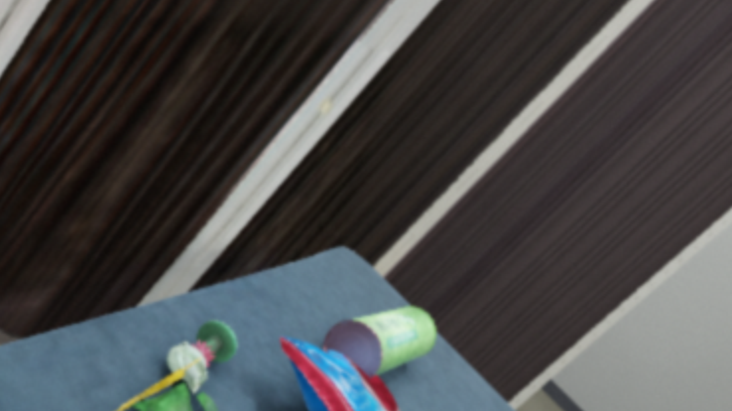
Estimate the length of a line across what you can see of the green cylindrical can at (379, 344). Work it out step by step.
Physical size ≈ 6.5 cm
Endpoints: (373, 313), (385, 371)
Size in the image = √((385 - 373)² + (371 - 313)²) = 59 px
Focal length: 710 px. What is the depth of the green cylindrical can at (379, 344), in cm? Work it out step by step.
Distance from the camera = focal length · physical size / size in the image = 710 · 6.5 / 59 = 78.2 cm
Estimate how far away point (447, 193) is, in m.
1.51
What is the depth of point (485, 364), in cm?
168.0
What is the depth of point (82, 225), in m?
1.18
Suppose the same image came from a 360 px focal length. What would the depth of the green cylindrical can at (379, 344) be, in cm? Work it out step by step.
Distance from the camera = focal length · physical size / size in the image = 360 · 6.5 / 59 = 39.7 cm
